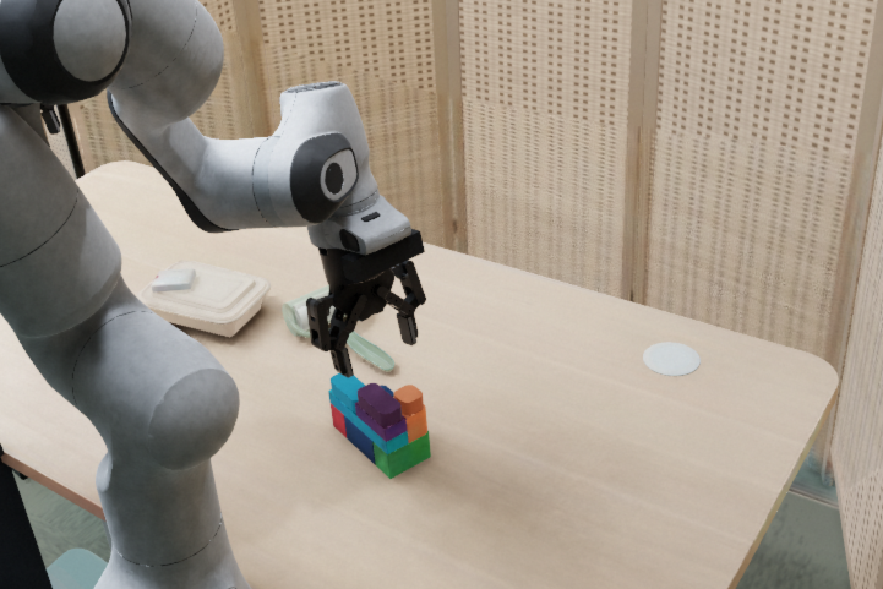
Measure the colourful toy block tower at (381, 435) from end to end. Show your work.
Actual size ≈ 11.1 cm
Edges: (375, 383), (386, 474)
Size in pixels = sqrt((386 - 375)^2 + (474 - 383)^2) = 92 px
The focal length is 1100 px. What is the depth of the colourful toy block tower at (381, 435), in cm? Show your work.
Depth = focal length * actual size / size in pixels = 1100 * 11.1 / 92 = 132.7 cm
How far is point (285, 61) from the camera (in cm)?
257.4
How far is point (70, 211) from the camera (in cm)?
84.1
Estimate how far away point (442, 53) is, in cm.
254.3
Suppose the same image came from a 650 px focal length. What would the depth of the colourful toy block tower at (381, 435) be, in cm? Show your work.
Depth = focal length * actual size / size in pixels = 650 * 11.1 / 92 = 78.4 cm
